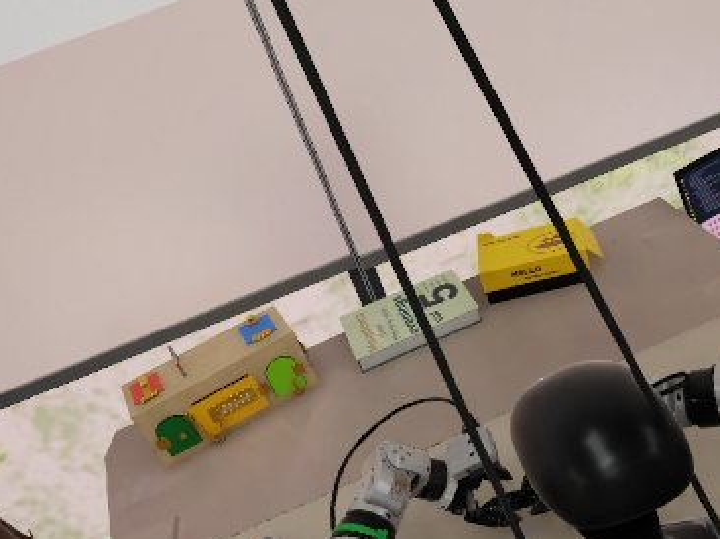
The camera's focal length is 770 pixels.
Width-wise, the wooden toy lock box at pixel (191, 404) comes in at 0.17m.
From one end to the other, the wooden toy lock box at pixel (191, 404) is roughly 0.30m.
